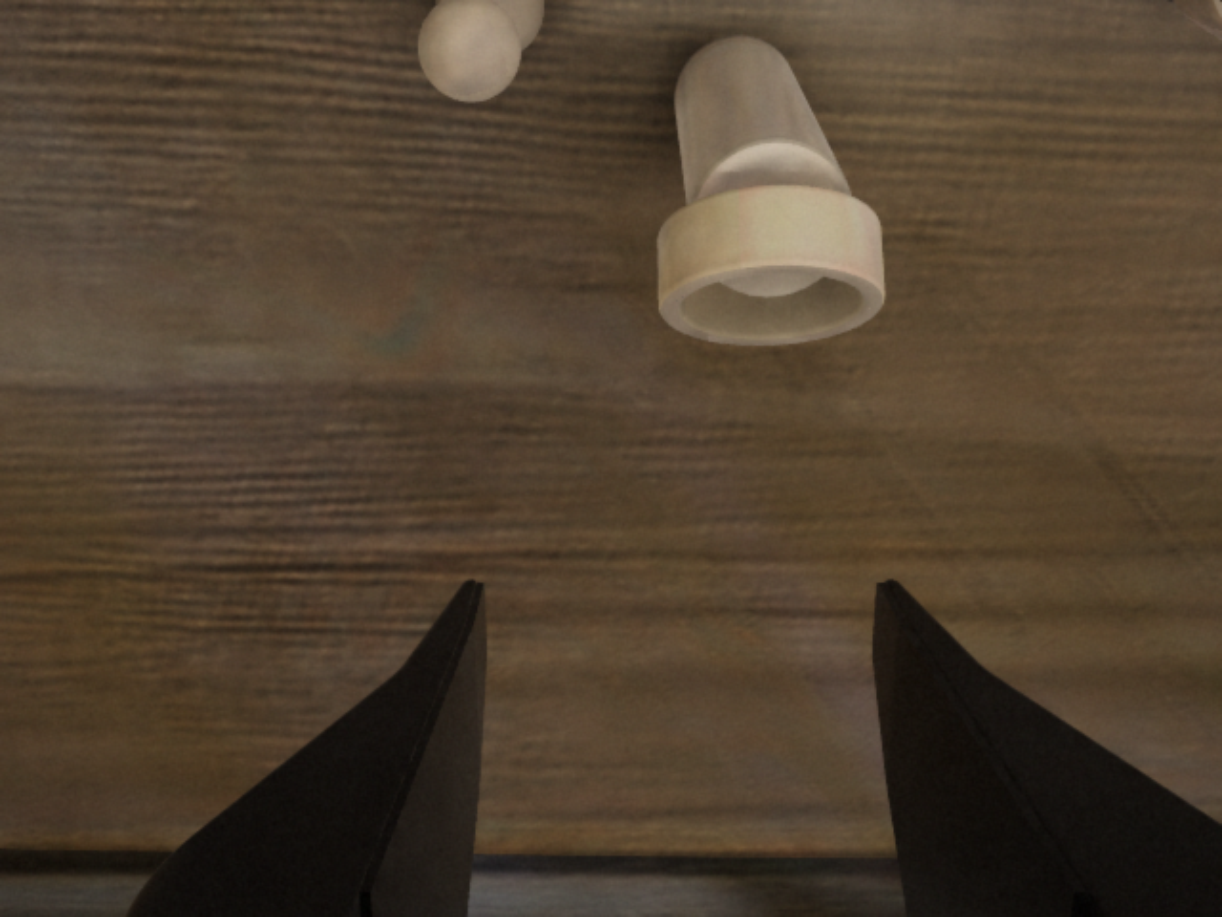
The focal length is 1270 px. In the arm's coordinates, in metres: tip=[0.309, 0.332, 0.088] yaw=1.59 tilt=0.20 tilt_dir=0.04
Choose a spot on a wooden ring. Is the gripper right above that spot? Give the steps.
Wooden ring: pixel (821, 224)
Spot straight below the gripper: (647, 240)
Gap right in the image ≈ 0.026 m
Gap up in the image ≈ 0.040 m
Image right, in the arm's axes = (cos(yaw), sin(yaw)) = (cos(1.59), sin(1.59)) = (-0.019, 1.000)
Image up, in the arm's axes = (-sin(yaw), cos(yaw)) = (-1.000, -0.019)
Move = gap right × image right + gap up × image up = 0.026 × (-0.019, 1.000) + 0.040 × (-1.000, -0.019) = (-0.040, 0.025) m
New position = tip + move = (0.309, 0.332) + (-0.040, 0.025) = (0.269, 0.357) m
Length of the move = √((-0.040)² + 0.025²) = 0.047 m
Lined up (within 0.02 m)? 0.047 ≥ 0.02, so no
